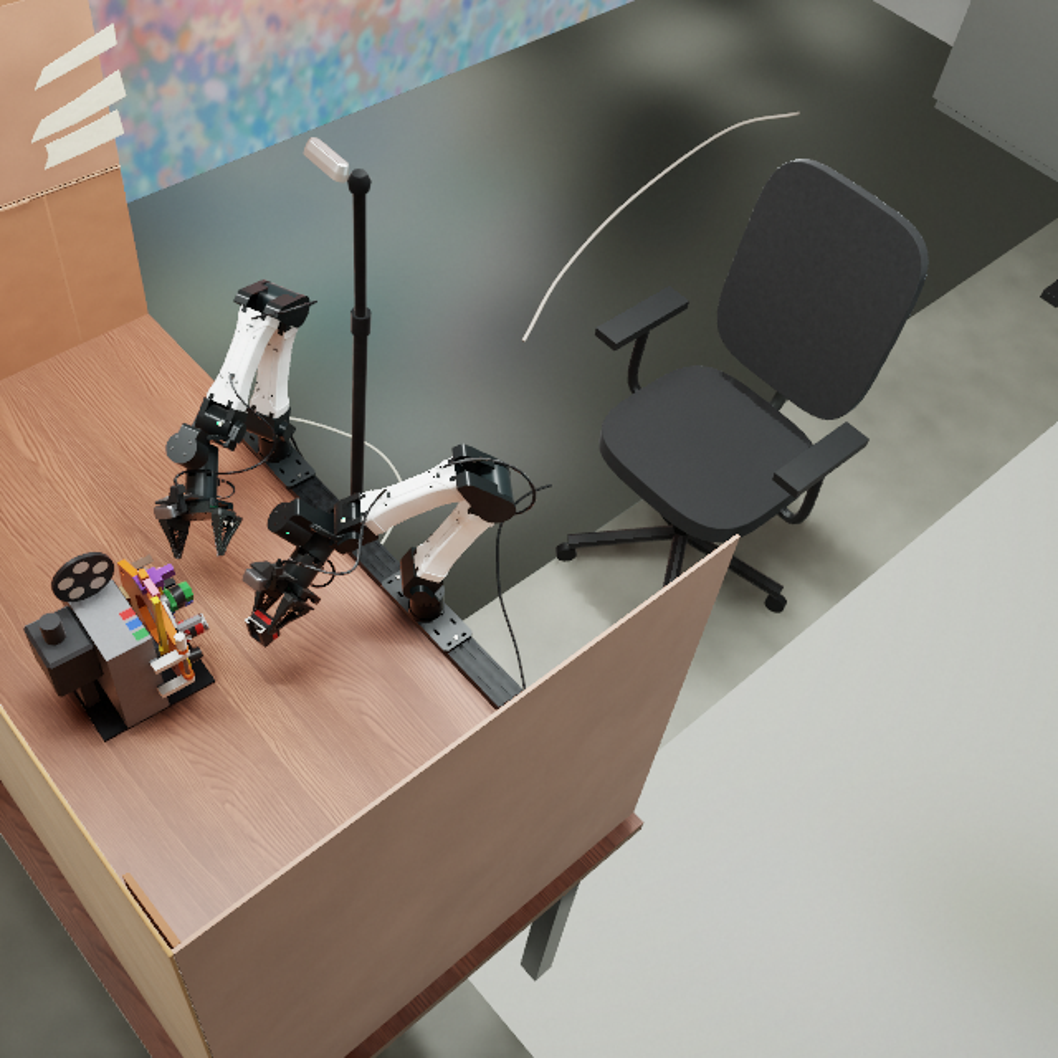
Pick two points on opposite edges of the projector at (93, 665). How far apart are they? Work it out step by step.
True size ≈ 18.7 cm
Edge pixels: (61, 695), (141, 621)
Apparent size = √((141 - 61)² + (695 - 621)²) = 109 px
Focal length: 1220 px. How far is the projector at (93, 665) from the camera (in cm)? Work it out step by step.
Depth = focal length × true size / apparent size = 1220 × 18.7 / 109 = 209.3 cm
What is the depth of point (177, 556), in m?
2.22
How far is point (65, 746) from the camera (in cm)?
211.3
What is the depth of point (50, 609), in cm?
227.9
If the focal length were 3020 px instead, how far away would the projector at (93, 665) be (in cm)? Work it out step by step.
Depth = focal length × true size / apparent size = 3020 × 18.7 / 109 = 518.1 cm
